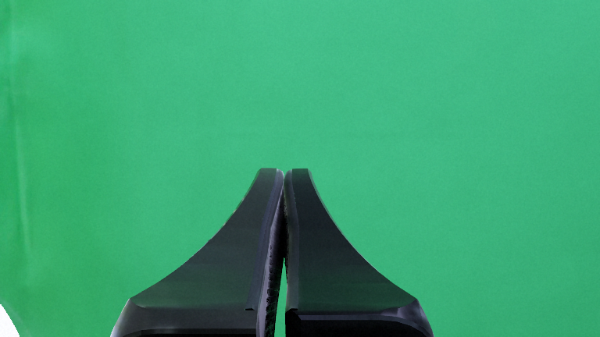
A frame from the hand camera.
Forward gap along the gripper's pointing direction between gripper tips and the spot at pixel 90,232?
A: 74 mm
B: 116 mm
C: 182 mm
D: 285 mm
Answer: D
What forward distance along the gripper's axis separates the fingertips from the spot at pixel 260,5?
A: 72 mm
B: 397 mm
C: 225 mm
D: 128 mm
Answer: B
From the wrist camera, does the spot at pixel 260,5 show up left or right of the gripper?
A: left
B: right
Answer: A
